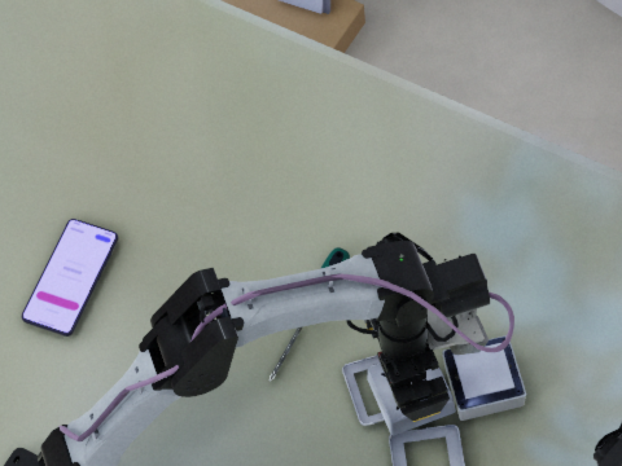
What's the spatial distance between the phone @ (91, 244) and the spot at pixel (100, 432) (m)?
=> Approximately 0.42 m.
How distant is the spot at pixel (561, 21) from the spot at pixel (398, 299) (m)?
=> Looks like 1.57 m.
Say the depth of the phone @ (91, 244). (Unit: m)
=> Somewhere near 3.10 m.
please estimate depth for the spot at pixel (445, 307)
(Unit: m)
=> The spot at pixel (445, 307) sits about 2.73 m away.
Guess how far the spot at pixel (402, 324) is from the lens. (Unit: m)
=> I'd estimate 2.70 m.
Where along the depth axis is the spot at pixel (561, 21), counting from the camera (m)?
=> 4.13 m, roughly.
